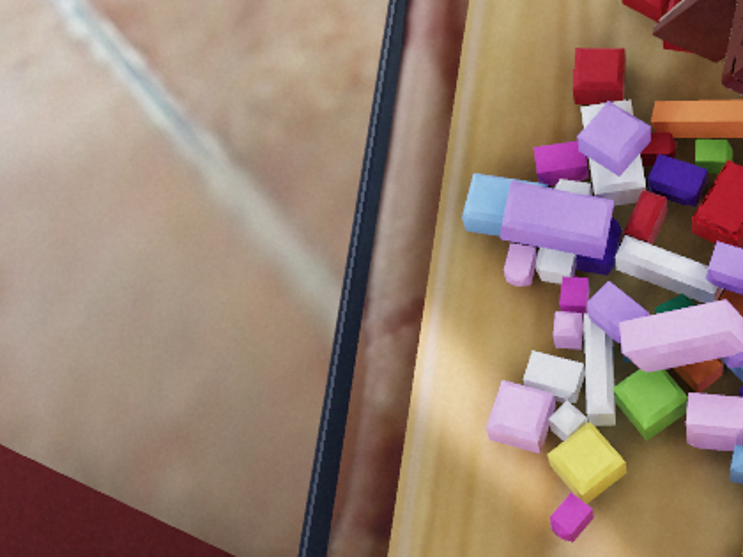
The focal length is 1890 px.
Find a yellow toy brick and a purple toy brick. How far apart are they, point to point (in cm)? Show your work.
Yellow toy brick: pixel (602, 469), depth ≈ 55.0 cm
Purple toy brick: pixel (582, 230), depth ≈ 57.9 cm
Offset in the image plane ≈ 6.8 cm
Depth offset = 57.9 - 55.0 = 2.9 cm
Straight-line distance = √(offset in the image plane² + depth offset²) = √(6.8² + 2.9²) = 7.4 cm
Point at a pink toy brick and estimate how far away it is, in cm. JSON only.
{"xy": [658, 343], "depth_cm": 54.6}
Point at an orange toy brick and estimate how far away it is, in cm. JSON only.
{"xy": [713, 119], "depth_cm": 59.4}
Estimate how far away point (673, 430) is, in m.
0.56
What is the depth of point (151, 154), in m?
1.22
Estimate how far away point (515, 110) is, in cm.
62.8
